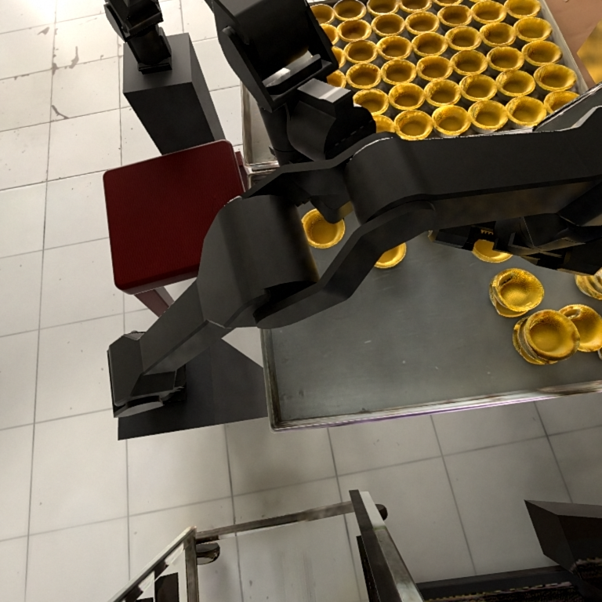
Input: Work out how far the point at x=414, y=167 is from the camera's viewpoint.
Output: Around 16.9 cm.
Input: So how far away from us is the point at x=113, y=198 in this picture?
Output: Around 69.9 cm.
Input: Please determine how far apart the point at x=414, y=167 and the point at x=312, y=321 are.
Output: Around 34.8 cm.
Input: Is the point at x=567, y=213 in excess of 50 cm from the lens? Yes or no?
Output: No.
